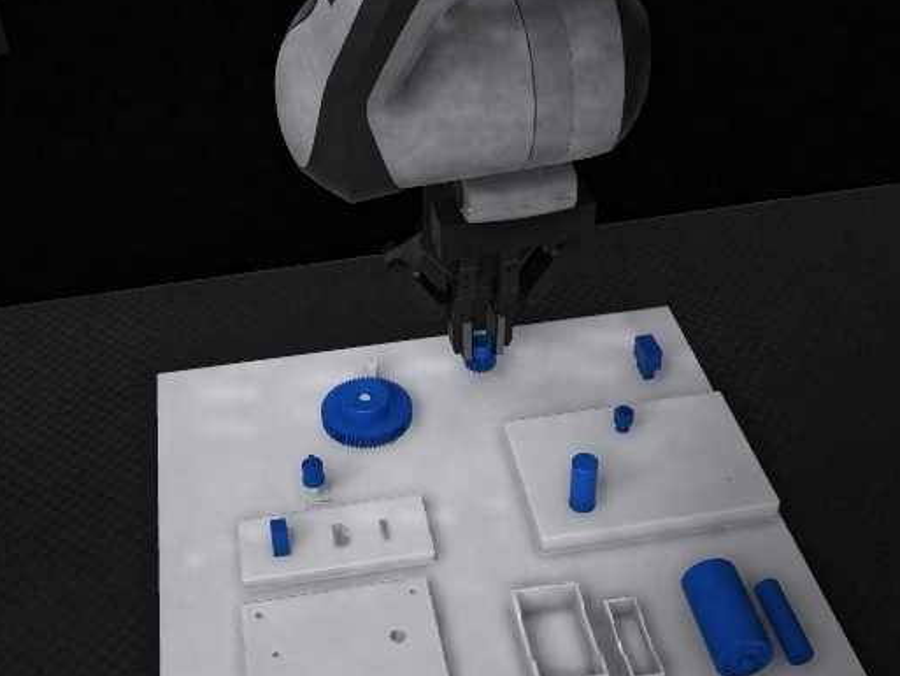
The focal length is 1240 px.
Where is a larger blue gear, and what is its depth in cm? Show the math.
Position in the image: (350, 411)
Opposite edges: (321, 412), (411, 412)
Span in the image = 411 - 321 = 90 px
Real span ~ 6.2 cm
Depth = focal length * real span / span in the image = 1240 * 6.2 / 90 = 85.4 cm
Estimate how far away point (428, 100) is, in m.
0.563
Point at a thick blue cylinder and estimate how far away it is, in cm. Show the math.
Position in the image: (720, 582)
Opposite edges: (699, 562), (752, 675)
Span in the image = sqrt((752 - 699)**2 + (675 - 562)**2) = 125 px
Real span ~ 6.6 cm
Depth = focal length * real span / span in the image = 1240 * 6.6 / 125 = 65.5 cm
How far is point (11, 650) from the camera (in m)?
0.723
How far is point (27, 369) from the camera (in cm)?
91.8
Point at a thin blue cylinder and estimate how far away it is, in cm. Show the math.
Position in the image: (790, 647)
Opposite edges: (762, 579), (804, 663)
Span in the image = sqrt((804 - 762)**2 + (663 - 579)**2) = 94 px
Real span ~ 5.2 cm
Depth = focal length * real span / span in the image = 1240 * 5.2 / 94 = 68.6 cm
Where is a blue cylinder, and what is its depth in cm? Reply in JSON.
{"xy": [585, 503], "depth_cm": 75.6}
